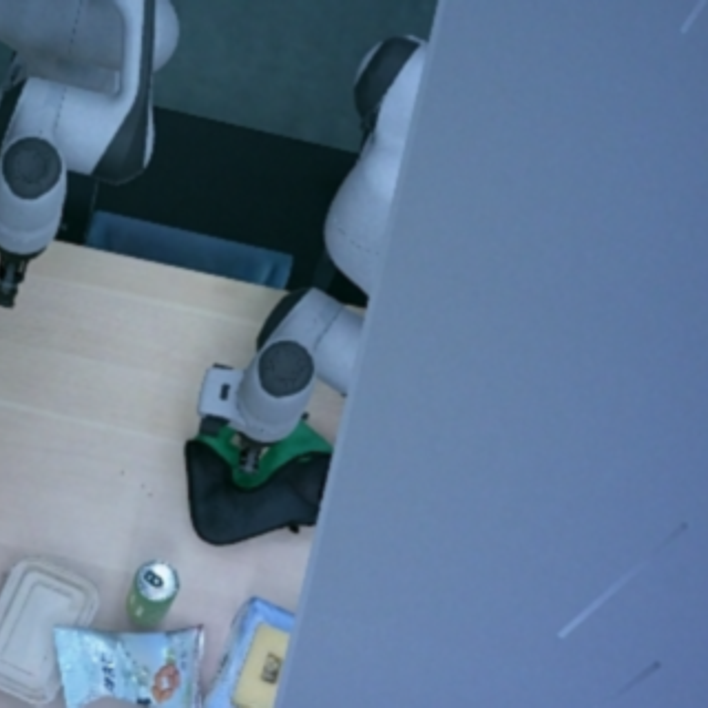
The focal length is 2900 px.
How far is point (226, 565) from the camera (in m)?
3.84
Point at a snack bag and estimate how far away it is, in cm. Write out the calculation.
Position in the image: (167, 678)
Edges: (128, 632), (128, 701)
Apparent size = 701 - 632 = 69 px
Physical size ≈ 8.9 cm
Depth = focal length × physical size / apparent size = 2900 × 8.9 / 69 = 374.1 cm
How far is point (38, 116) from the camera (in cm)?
332.7
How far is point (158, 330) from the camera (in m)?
3.92
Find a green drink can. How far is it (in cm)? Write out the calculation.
Position in the image: (155, 600)
Edges: (130, 584), (173, 601)
Apparent size = √((173 - 130)² + (601 - 584)²) = 46 px
Physical size ≈ 5.9 cm
Depth = focal length × physical size / apparent size = 2900 × 5.9 / 46 = 372.0 cm
